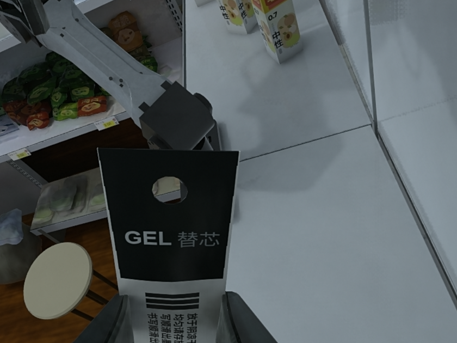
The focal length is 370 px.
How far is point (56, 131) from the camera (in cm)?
147.7
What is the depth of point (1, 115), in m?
1.749
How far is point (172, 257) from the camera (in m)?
0.083
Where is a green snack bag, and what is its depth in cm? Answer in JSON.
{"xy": [37, 95], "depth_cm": 152.8}
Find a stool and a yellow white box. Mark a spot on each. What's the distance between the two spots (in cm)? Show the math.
Stool: pixel (53, 299), depth ≈ 137.2 cm
Yellow white box: pixel (275, 23), depth ≈ 58.4 cm
Offset in the image plane ≈ 93.4 cm
Depth offset = 137.2 - 58.4 = 78.8 cm
Total distance = sqrt(offset in the image plane^2 + depth offset^2) = sqrt(93.4^2 + 78.8^2) = 122.2 cm
